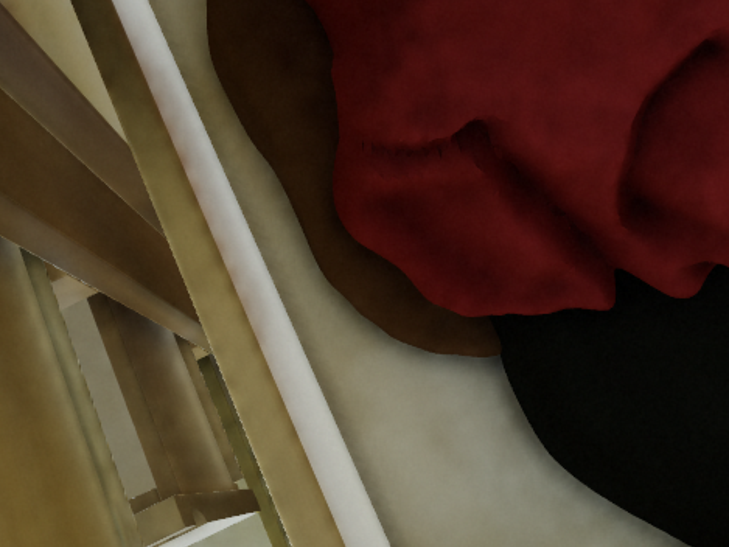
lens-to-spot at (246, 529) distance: 82.0 centimetres
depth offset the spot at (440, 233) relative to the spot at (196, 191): 7.1 centimetres
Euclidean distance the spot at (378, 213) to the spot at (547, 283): 7.3 centimetres
